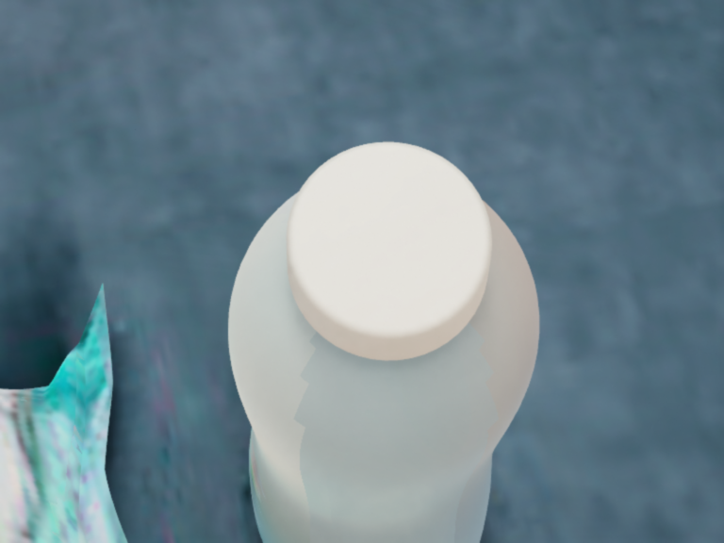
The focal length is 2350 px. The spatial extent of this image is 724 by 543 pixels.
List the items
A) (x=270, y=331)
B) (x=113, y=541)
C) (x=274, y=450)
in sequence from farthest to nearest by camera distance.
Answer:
(x=113, y=541)
(x=274, y=450)
(x=270, y=331)

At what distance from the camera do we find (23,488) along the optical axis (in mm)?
667

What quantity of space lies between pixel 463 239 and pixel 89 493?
0.234 metres

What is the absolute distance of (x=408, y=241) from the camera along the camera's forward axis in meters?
0.480

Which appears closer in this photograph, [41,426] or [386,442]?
[386,442]

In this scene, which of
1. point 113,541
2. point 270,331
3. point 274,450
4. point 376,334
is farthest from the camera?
point 113,541

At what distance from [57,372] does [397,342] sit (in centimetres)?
24.0

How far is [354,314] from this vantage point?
475 mm

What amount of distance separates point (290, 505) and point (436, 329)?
138 millimetres

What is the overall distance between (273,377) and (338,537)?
0.334 feet

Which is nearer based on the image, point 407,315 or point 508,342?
point 407,315

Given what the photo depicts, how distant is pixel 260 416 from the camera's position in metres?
0.527

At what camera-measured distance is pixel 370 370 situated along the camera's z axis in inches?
19.54

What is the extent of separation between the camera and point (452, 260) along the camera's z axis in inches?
18.85

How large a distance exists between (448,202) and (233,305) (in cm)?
6.7

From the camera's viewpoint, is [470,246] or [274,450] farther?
[274,450]

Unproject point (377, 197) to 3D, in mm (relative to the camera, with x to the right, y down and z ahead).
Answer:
(3, -15, 484)

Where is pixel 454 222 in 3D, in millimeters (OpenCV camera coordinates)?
(19, -10, 482)

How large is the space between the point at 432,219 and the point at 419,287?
0.015m

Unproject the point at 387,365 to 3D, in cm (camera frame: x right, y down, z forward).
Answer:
(0.5, 2.0, 49.5)

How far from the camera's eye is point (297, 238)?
0.480m

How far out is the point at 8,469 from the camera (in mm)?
667

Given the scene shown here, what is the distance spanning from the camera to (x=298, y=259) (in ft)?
1.571
